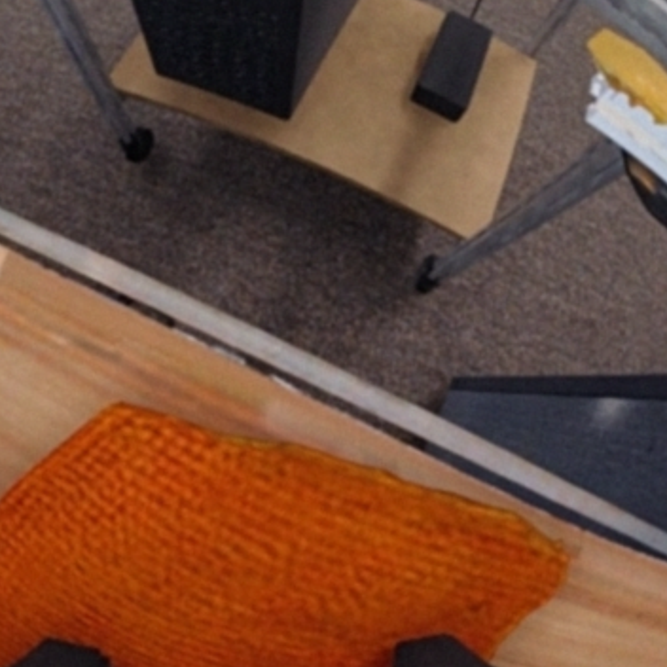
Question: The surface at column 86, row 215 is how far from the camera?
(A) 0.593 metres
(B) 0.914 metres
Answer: A

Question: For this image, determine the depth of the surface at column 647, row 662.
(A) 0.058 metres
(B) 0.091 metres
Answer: B

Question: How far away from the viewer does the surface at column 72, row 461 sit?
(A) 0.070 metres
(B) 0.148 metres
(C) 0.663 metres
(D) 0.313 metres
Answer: A

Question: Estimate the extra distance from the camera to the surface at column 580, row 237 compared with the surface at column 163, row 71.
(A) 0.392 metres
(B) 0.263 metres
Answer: B

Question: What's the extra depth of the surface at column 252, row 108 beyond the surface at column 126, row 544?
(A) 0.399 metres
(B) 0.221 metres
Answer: A

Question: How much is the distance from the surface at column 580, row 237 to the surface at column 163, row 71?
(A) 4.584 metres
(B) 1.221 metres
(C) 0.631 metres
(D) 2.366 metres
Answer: C

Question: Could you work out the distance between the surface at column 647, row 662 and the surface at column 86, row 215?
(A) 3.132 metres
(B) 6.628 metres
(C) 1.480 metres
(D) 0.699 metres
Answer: D

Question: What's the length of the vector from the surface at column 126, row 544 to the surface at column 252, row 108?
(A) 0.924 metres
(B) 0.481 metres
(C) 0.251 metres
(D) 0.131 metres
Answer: B

